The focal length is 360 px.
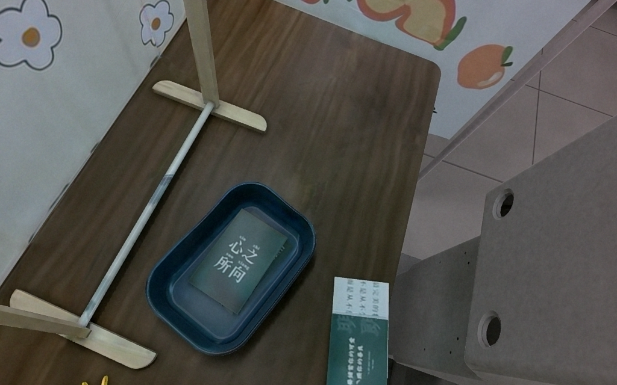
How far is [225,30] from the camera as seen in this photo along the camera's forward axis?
76.3 cm

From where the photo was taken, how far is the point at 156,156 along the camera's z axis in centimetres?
64.1

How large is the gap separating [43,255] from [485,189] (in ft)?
5.141

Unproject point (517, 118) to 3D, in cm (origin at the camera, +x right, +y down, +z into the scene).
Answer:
(101.4, -35.7, 174.7)

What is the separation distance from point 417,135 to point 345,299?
14.26 inches

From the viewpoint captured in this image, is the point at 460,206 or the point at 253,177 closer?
the point at 253,177

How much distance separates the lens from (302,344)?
56.3 centimetres

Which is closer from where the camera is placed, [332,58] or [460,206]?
[332,58]

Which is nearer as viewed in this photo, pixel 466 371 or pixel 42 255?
pixel 466 371

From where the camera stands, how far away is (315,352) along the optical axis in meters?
0.562

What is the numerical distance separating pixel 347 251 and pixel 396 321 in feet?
0.582

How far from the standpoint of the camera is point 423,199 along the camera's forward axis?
1.518m

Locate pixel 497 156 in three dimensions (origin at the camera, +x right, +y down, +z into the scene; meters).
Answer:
(0.864, -0.164, 1.650)

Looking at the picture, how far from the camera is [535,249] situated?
0.927 feet

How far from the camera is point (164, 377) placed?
522 mm

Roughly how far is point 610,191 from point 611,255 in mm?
44

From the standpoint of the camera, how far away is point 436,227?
148.0 centimetres
